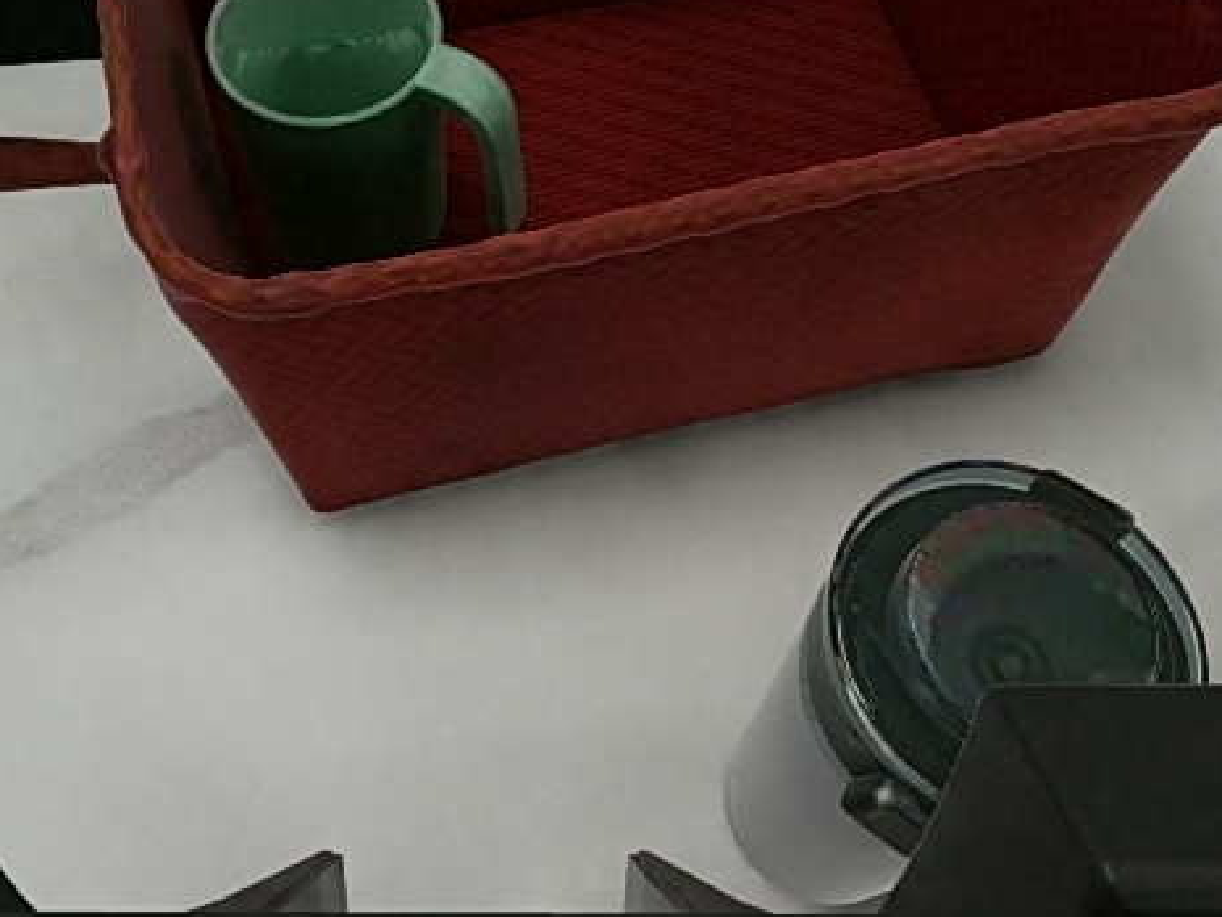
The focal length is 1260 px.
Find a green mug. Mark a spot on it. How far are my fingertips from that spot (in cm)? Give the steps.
Where the fingertips would meet: pixel (485, 880), depth: about 15.4 cm
Green mug: pixel (321, 95), depth: about 53.8 cm
Ahead = object depth - fingertip depth = 53.8 - 15.4 = 38.4 cm
Right of the fingertips: about -7.4 cm
Down from the fingertips: about -18.4 cm
Straight-line distance = sqrt(ahead^2 + right^2 + down^2) = sqrt(38.4^2 + (-7.4)^2 + (-18.4)^2) = 43.2 cm
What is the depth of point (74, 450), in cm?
50.8
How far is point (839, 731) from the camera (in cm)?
27.5
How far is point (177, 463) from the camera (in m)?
0.505
